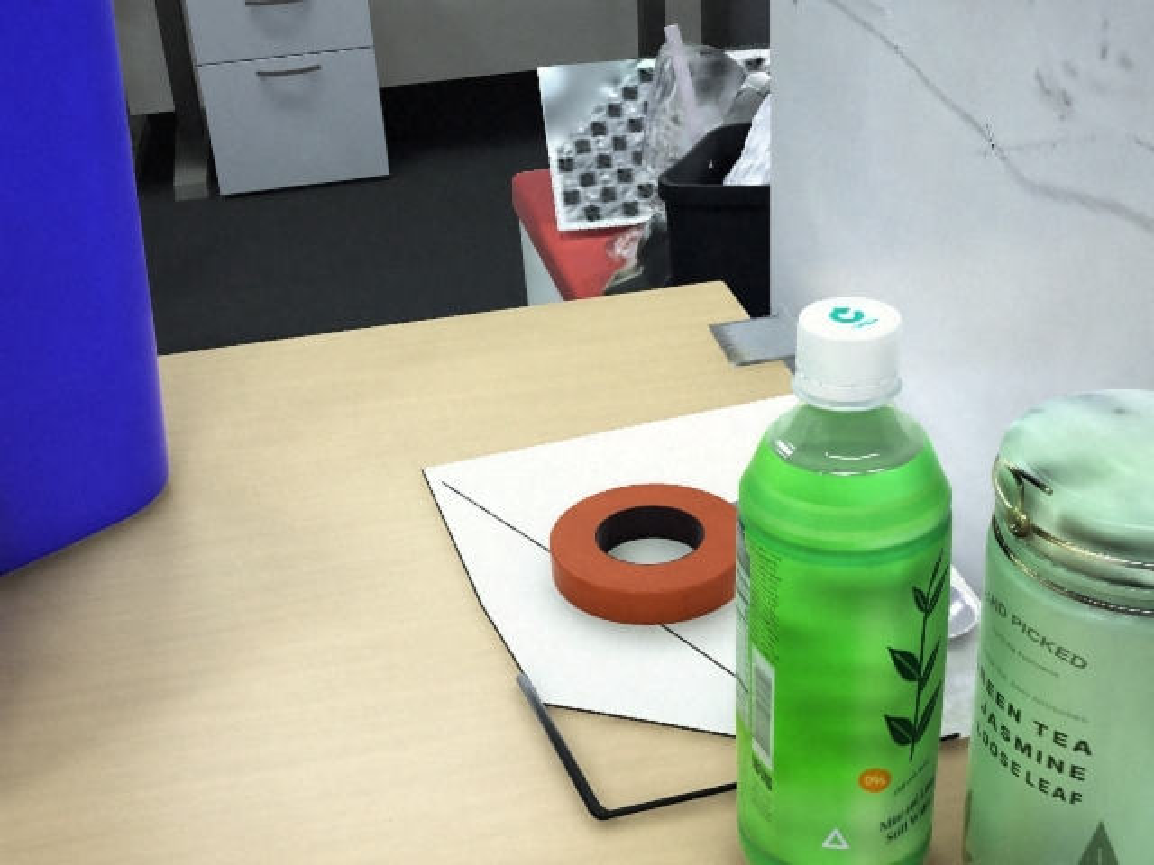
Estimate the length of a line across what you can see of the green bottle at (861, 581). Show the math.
Actual size ≈ 6.6 cm
Endpoints: (735, 581), (949, 581)
Size in pixels = 949 − 735 = 214 px
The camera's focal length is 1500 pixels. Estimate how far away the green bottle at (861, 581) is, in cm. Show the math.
Depth = focal length × actual size / size in pixels = 1500 × 6.6 / 214 = 46.3 cm
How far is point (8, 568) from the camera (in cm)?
71.7
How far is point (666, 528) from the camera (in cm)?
70.9
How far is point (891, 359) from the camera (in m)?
0.430
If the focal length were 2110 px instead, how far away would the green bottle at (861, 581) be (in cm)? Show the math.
Depth = focal length × actual size / size in pixels = 2110 × 6.6 / 214 = 65.1 cm
